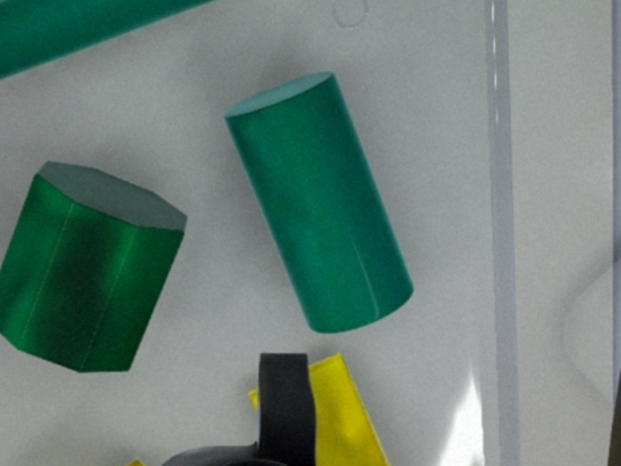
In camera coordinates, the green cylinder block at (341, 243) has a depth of 27.7 centimeters.
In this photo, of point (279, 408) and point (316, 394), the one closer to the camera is point (279, 408).
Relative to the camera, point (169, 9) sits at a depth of 27.1 centimeters.
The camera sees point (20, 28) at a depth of 26.4 centimeters.
